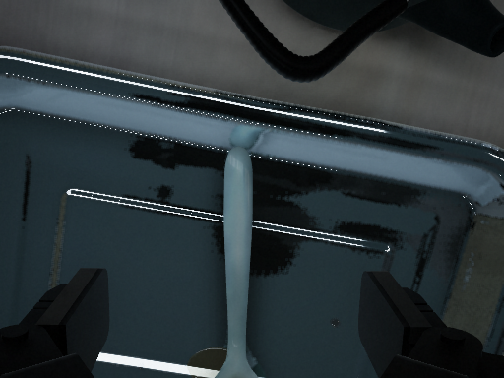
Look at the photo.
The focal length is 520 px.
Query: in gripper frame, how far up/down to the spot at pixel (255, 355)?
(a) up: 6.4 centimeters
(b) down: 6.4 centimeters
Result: (b)
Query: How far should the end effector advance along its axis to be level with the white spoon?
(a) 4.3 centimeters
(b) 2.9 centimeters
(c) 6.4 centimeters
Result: (c)
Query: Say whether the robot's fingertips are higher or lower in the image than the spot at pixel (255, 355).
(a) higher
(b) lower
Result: (a)
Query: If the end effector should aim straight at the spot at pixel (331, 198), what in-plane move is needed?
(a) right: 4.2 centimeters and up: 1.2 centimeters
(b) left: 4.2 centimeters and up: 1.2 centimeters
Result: (a)
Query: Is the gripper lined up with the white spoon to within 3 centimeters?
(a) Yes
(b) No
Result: (a)
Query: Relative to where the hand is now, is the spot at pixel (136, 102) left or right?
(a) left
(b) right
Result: (a)
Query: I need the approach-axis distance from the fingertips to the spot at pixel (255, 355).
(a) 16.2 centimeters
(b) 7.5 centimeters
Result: (b)
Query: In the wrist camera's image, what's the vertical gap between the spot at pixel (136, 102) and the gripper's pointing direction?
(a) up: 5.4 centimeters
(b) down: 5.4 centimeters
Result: (a)
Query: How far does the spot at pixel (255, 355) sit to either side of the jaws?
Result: Right: 0.9 centimeters.
